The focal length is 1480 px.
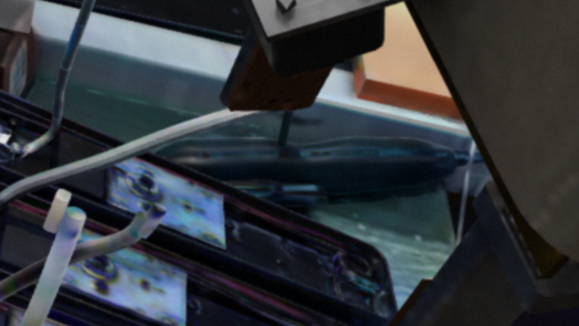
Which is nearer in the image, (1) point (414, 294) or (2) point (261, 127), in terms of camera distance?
(1) point (414, 294)

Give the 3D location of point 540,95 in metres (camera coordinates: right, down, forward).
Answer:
(0.045, -0.012, 0.263)

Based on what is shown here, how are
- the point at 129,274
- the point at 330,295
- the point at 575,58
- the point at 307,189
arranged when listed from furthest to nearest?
the point at 307,189, the point at 330,295, the point at 129,274, the point at 575,58

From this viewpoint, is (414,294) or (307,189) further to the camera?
(307,189)

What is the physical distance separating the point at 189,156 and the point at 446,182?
10.37 inches

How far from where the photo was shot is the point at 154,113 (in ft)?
3.515

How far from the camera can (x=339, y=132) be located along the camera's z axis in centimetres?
111.8

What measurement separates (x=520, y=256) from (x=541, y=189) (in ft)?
0.059

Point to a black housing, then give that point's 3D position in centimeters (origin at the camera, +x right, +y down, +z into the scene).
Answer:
(70, 239), at (-8.3, 2.9, 55.8)

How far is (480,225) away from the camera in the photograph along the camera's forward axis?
11.72 inches

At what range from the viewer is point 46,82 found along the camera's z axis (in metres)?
1.058

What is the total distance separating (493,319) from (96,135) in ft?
2.009

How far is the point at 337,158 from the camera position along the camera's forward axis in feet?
3.405

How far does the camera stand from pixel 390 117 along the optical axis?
1114mm

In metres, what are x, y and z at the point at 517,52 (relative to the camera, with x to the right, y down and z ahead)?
(0.042, -0.020, 0.268)

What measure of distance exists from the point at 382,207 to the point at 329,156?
66mm

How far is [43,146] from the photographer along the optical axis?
901 mm

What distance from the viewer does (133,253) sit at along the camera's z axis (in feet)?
2.820
